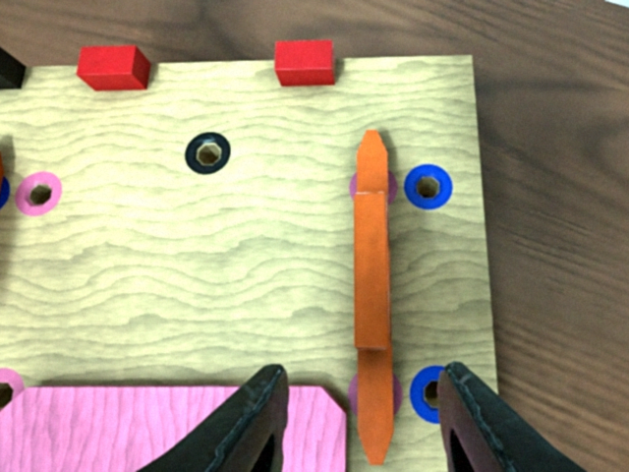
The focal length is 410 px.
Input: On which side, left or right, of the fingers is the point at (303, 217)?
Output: Left.
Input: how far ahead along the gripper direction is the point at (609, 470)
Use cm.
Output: 7.0 centimeters.
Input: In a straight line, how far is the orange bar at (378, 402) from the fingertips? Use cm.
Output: 4.7 centimeters.
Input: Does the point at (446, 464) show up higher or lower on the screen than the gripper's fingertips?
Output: Lower.
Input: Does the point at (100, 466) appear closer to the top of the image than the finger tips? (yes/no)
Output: No.
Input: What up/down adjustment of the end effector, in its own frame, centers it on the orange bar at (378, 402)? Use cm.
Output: 3.7 centimeters down.
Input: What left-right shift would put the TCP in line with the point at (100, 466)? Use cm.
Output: 9.3 centimeters to the left.
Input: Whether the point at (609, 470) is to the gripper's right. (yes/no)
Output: Yes.
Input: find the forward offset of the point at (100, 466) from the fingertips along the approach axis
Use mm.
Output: 21 millimeters.
